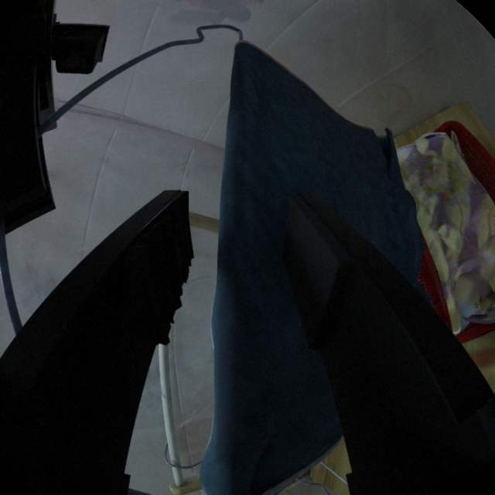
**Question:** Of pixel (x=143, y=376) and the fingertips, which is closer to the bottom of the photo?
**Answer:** pixel (x=143, y=376)

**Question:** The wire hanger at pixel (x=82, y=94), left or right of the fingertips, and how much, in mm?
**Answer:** left: 70 mm

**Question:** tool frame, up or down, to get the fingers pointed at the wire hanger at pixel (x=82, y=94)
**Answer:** up

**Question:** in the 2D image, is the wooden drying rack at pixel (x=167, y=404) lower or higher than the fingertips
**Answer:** lower

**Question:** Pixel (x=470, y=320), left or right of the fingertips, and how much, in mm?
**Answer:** right: 350 mm

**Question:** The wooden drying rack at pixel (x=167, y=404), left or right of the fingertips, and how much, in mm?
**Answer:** left: 98 mm

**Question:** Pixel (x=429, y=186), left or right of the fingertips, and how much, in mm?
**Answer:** right: 326 mm

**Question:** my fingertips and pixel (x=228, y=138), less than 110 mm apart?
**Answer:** yes

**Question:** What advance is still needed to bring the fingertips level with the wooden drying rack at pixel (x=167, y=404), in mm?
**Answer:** around 26 mm

